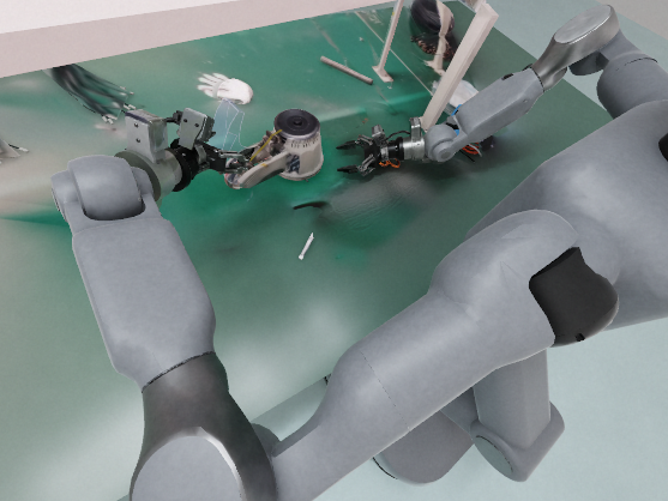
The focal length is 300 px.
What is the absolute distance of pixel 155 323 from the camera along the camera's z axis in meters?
0.278

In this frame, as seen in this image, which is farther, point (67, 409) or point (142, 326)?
point (67, 409)

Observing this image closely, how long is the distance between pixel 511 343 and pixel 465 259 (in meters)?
0.078

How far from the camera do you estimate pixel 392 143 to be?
0.838m

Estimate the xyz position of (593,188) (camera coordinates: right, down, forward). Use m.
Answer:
(0.255, -0.061, 0.290)

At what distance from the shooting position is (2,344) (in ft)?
1.861

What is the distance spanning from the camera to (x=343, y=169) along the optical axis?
85.7 centimetres

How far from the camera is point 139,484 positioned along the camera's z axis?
21.4 centimetres

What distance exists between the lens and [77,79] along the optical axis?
888mm

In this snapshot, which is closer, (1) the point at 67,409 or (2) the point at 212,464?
(2) the point at 212,464

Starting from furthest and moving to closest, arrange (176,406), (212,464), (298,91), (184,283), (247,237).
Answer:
(298,91) > (247,237) > (184,283) > (176,406) > (212,464)

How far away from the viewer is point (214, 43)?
1090mm

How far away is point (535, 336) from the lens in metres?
0.246

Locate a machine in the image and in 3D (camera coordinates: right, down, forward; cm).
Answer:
(288,157), at (-12.1, -24.6, 77.6)

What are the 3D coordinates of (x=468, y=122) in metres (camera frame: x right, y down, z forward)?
(0.346, -0.330, 0.757)

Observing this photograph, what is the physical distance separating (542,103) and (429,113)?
2.045 feet

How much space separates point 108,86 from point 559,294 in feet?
4.019

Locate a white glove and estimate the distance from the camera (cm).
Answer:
(242,96), 95.2 cm

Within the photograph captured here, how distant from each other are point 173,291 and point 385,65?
126.4cm
